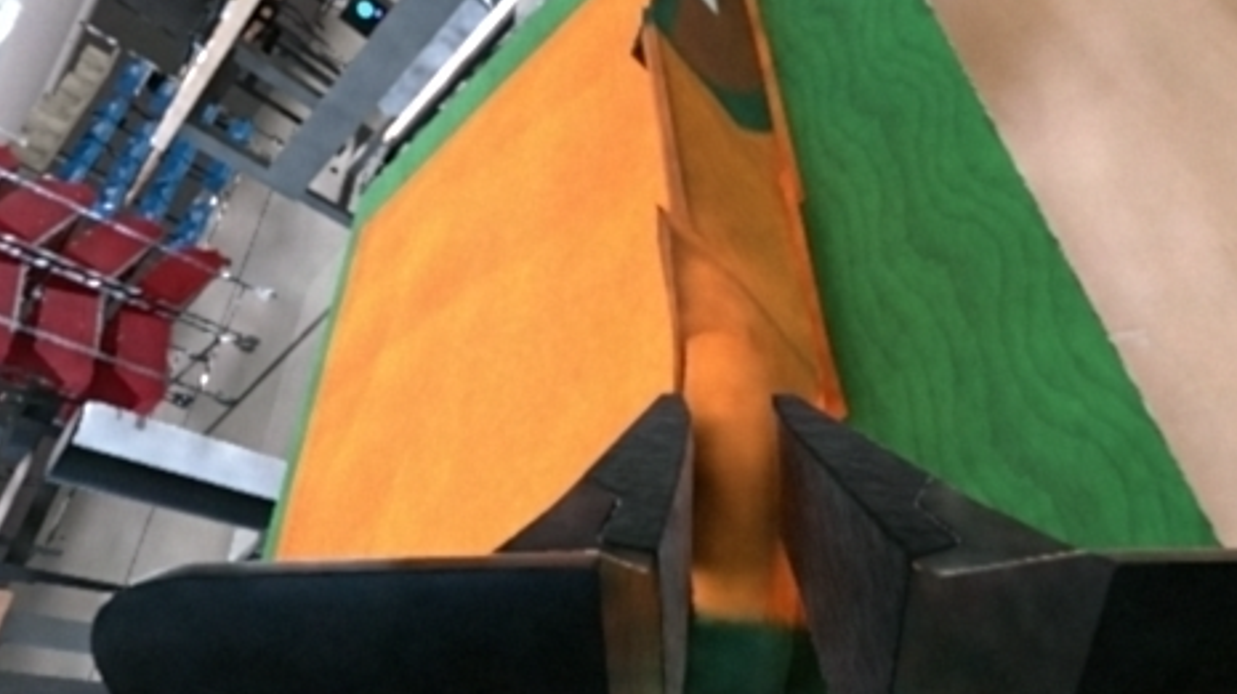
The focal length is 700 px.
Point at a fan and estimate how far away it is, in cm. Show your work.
Location: (184, 479)
Edges: (156, 507), (176, 428)
Size in pixels = √((176 - 156)² + (507 - 428)²) = 81 px
Physical size ≈ 15.8 cm
Depth = focal length · physical size / size in pixels = 700 · 15.8 / 81 = 136.5 cm
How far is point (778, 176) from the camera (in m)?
0.218
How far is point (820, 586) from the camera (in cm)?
8.6
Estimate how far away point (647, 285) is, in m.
0.252
